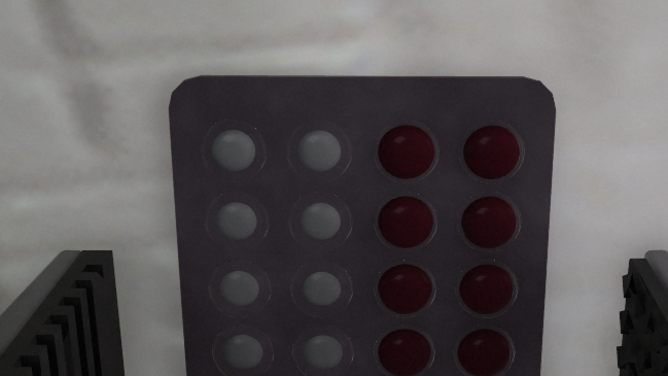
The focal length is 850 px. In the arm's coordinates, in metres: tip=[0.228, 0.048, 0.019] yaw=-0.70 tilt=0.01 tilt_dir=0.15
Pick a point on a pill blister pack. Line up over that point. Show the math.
Pill blister pack: at (340, 250)
Where the gripper would land: (366, 308)
Offset right in the picture ≈ -0.003 m
Offset up in the picture ≈ 0.009 m
Picture right, in the arm's axes = (cos(yaw), sin(yaw)) = (cos(-0.70), sin(-0.70)) = (0.765, -0.644)
Picture up, in the arm's axes = (-sin(yaw), cos(yaw)) = (0.644, 0.765)
Move = offset right * picture right + offset up * picture up = -0.003 * (0.765, -0.644) + 0.009 * (0.644, 0.765) = (0.004, 0.009) m
New position = tip + move = (0.228, 0.048) + (0.004, 0.009) = (0.232, 0.057) m
Length of the move = sqrt(0.004^2 + 0.009^2) = 0.010 m
Lined up before moving (within 0.02 m)? 0.010 < 0.02, so yes
